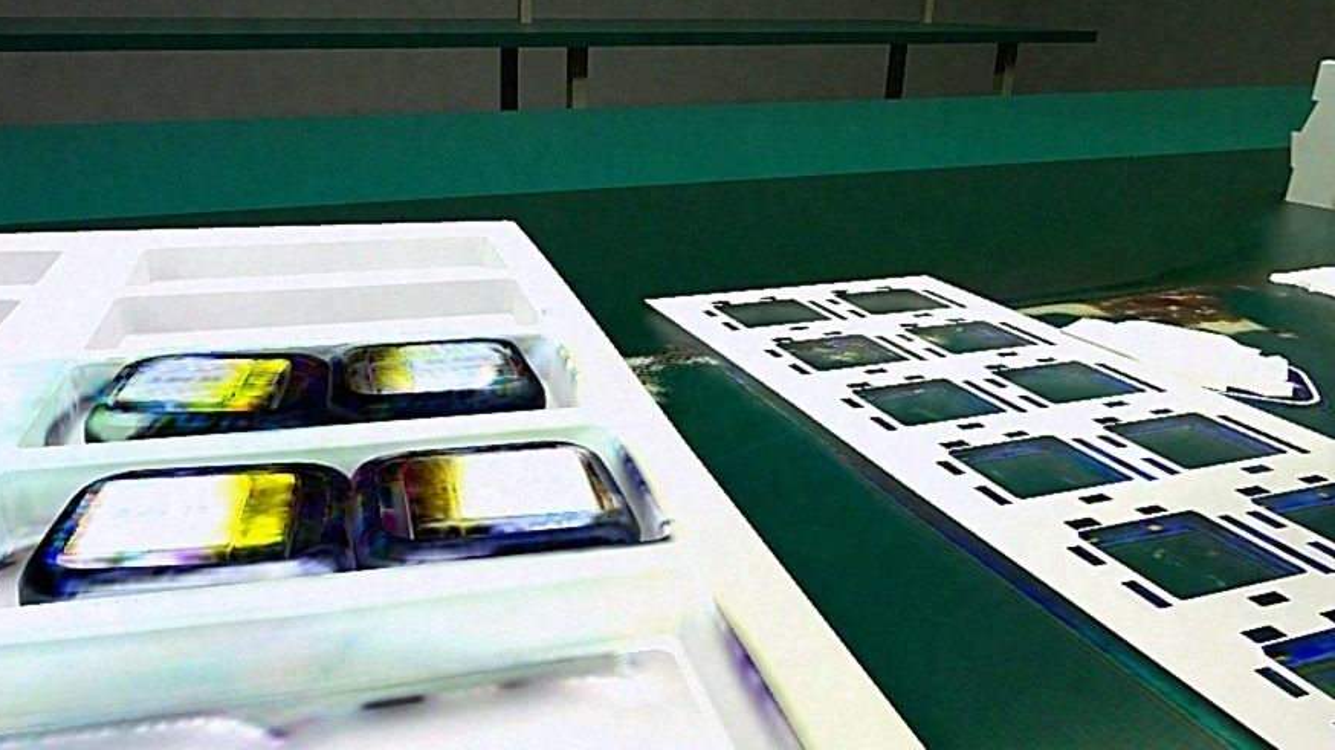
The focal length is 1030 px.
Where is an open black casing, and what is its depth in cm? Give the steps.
Position in the image: (402, 494)
Opposite edges: (352, 514), (618, 486)
Span in pixels = √((618 - 352)² + (514 - 486)²) = 267 px
Real span ≈ 4.6 cm
Distance = focal length · real span / span in pixels = 1030 · 4.6 / 267 = 17.7 cm
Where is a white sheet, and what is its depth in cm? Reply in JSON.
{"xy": [1175, 631], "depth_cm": 17.5}
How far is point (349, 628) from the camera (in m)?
0.150
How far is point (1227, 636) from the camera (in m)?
0.174
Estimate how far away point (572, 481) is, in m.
0.183
